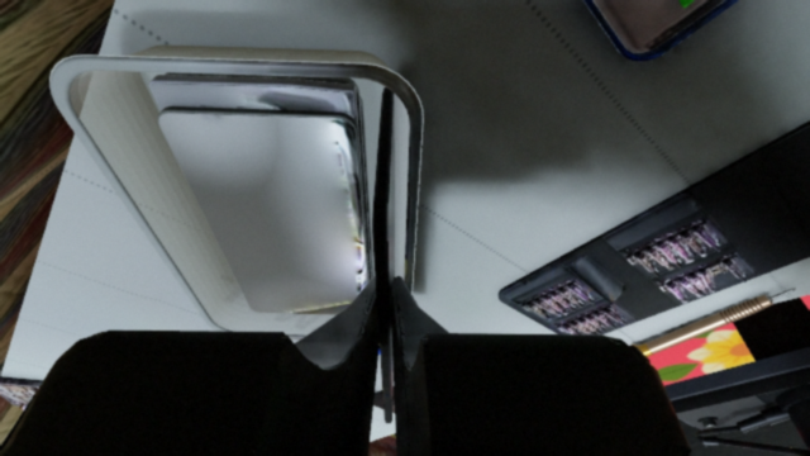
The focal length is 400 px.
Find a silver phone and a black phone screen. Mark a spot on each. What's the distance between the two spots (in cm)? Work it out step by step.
Silver phone: at (248, 98), depth ≈ 14.1 cm
Black phone screen: at (382, 234), depth ≈ 10.1 cm
Offset in the image plane ≈ 6.8 cm
Depth offset = 14.1 - 10.1 = 4.0 cm
Straight-line distance = √(offset in the image plane² + depth offset²) = √(6.8² + 4.0²) = 7.9 cm
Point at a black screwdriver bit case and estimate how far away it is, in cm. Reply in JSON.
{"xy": [770, 238], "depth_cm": 21.9}
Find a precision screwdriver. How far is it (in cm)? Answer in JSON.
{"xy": [714, 319], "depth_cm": 27.6}
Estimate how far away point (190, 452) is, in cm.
2.9
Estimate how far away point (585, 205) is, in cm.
20.7
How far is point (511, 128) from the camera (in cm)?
17.4
